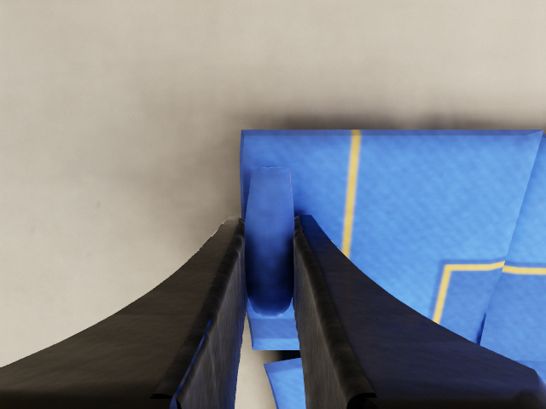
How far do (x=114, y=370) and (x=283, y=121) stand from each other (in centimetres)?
10.4

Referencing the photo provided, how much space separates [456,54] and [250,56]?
73mm

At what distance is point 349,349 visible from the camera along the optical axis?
0.042 m

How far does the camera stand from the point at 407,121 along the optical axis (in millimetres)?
127

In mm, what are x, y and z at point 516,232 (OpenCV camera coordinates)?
(78, 9, 113)

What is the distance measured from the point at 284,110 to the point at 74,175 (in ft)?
0.264

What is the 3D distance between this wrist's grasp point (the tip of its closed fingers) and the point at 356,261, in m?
0.029

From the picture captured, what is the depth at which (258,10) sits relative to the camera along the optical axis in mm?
122

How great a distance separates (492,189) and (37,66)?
6.13 inches

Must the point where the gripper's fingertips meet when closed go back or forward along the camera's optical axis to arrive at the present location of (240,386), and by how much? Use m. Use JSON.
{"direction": "forward", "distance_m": 0.037}

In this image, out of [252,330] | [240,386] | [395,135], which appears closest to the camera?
[395,135]

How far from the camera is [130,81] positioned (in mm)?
125

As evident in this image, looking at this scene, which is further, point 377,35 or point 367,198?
point 377,35

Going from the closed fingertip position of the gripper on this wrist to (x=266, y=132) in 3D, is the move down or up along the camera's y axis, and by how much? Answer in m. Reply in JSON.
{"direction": "up", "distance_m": 0.030}

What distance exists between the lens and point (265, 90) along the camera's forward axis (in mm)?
126

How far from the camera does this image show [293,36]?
123 mm

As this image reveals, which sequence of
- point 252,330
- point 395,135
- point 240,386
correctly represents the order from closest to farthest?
1. point 395,135
2. point 252,330
3. point 240,386

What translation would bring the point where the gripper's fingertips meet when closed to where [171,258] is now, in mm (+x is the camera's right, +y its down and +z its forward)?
(-38, 9, 31)

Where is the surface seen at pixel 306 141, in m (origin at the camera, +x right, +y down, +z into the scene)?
(0.009, -0.017, 0.093)

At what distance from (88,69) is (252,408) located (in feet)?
0.468

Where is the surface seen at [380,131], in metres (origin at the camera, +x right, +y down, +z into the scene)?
(0.029, -0.020, 0.097)

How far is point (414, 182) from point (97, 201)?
11.0 cm

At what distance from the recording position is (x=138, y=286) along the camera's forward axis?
0.135m

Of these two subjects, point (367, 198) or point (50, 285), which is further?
point (50, 285)

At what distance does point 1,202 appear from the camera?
131mm

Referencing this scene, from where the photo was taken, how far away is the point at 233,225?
89 mm

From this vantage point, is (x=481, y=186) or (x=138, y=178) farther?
(x=138, y=178)
